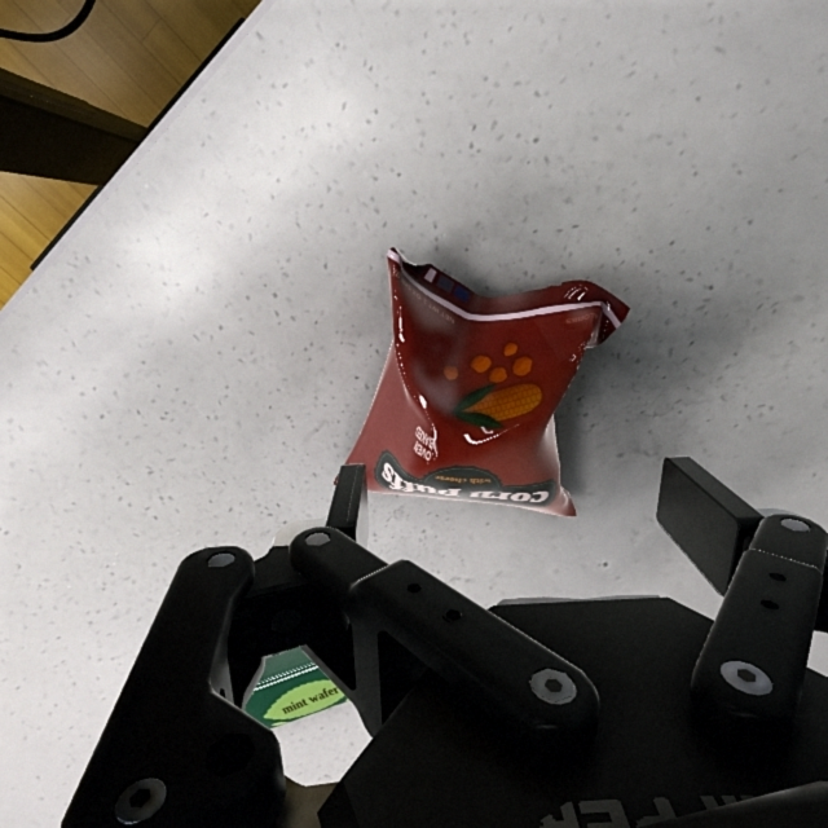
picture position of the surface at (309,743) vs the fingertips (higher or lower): lower
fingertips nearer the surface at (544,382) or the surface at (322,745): the surface at (544,382)
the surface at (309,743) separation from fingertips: 12.6in
